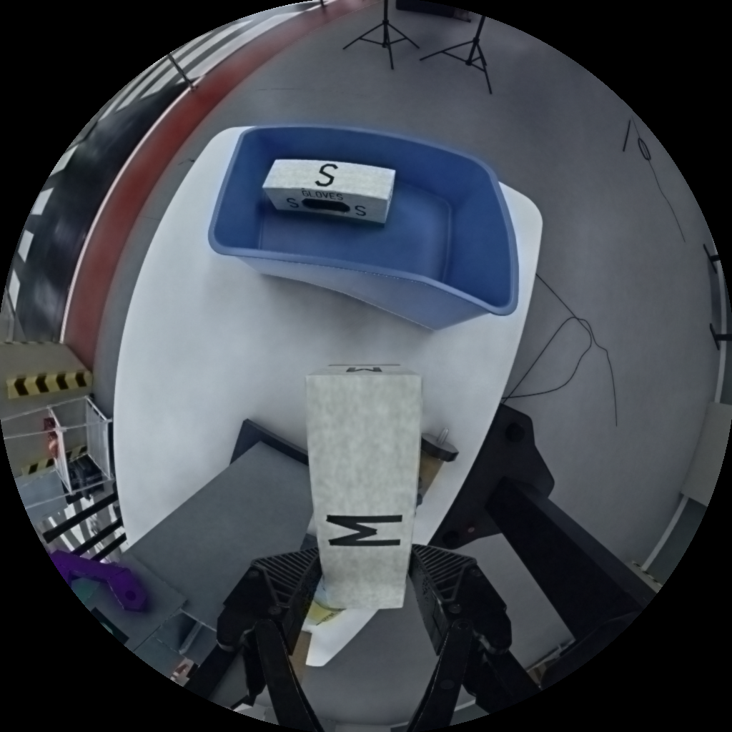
Q: Estimate the distance between the camera and the empty small box near (347, 194).
A: 219 mm
Q: What's the depth to the rack near (93, 423)?
A: 942 mm
Q: Which is nearer to the camera, would you say: the medium glove box near (344, 463) or the black end cap near (433, 444)?
A: The medium glove box
